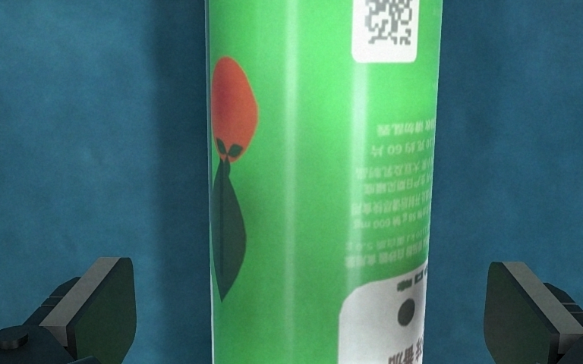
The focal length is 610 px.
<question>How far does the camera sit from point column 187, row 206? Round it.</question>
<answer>21 centimetres from the camera.</answer>
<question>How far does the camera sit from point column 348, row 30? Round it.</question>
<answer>14 centimetres from the camera.</answer>
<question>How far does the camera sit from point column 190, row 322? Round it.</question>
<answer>22 centimetres from the camera.</answer>
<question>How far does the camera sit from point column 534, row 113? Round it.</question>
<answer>23 centimetres from the camera.</answer>
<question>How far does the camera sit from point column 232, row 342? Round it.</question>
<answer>17 centimetres from the camera.</answer>
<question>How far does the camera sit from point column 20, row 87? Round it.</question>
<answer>19 centimetres from the camera.</answer>
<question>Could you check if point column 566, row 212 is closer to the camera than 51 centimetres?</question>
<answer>Yes.</answer>
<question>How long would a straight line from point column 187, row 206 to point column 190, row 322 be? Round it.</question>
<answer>Close to 4 centimetres.</answer>
